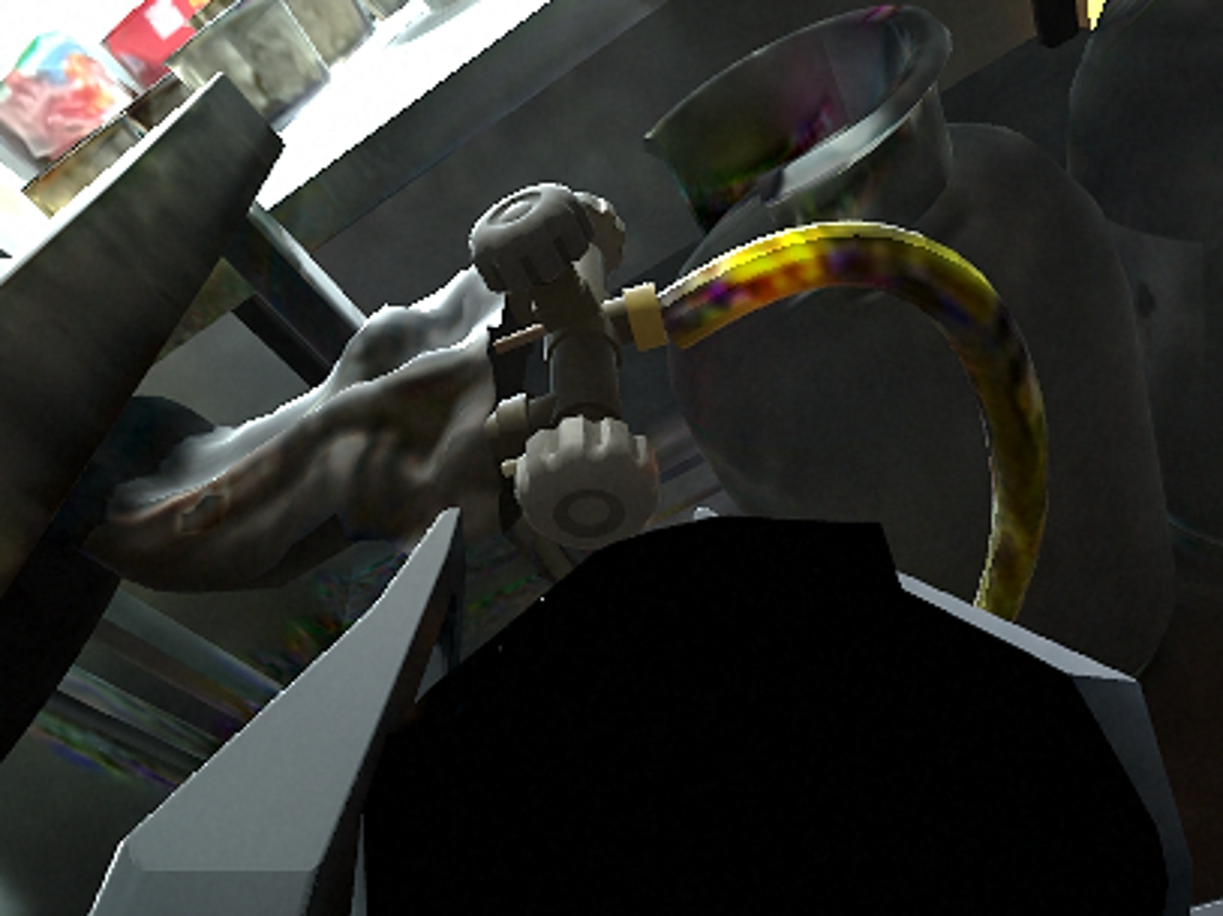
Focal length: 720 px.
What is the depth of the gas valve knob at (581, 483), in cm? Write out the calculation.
Real size ≈ 2.8 cm
Edges: (516, 483), (660, 483)
Size in pixels = 660 - 516 = 144 px
Distance = focal length * real size / size in pixels = 720 * 2.8 / 144 = 14.0 cm
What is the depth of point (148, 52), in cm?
93.5
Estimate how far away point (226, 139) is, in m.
0.34
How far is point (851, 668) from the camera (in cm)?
2.1
